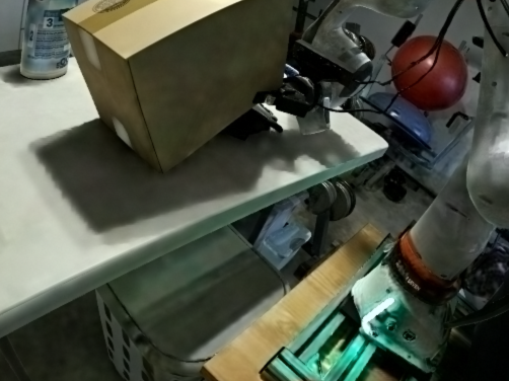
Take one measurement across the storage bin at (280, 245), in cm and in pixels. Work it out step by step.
Actual span ≈ 13.3 cm
Opposite edges: (275, 232), (295, 252)
Span in pixels = √((295 - 275)² + (252 - 232)²) = 28 px
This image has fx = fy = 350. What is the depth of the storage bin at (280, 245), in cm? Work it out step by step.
Depth = focal length · actual span / span in pixels = 350 · 13.3 / 28 = 166.2 cm
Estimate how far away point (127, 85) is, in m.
0.329
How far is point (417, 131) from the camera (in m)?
2.121
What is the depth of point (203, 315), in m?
0.641
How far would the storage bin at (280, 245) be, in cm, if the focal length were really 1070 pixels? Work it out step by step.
Depth = focal length · actual span / span in pixels = 1070 · 13.3 / 28 = 508.2 cm
